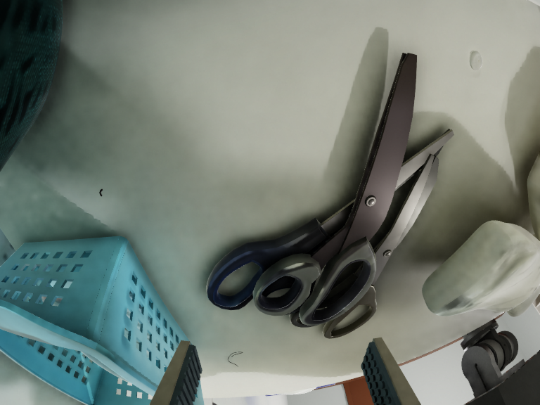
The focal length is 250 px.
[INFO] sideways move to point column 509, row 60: Right by 16 cm
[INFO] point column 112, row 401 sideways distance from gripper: Left by 18 cm
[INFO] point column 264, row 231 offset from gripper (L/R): Left by 1 cm
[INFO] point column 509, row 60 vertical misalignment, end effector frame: Up by 16 cm
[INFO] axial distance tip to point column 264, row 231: 6 cm
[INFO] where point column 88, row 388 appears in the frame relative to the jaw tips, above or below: Below
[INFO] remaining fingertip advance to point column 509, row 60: 3 cm
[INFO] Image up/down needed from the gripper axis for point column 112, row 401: Down
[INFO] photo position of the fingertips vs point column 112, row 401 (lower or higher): Higher
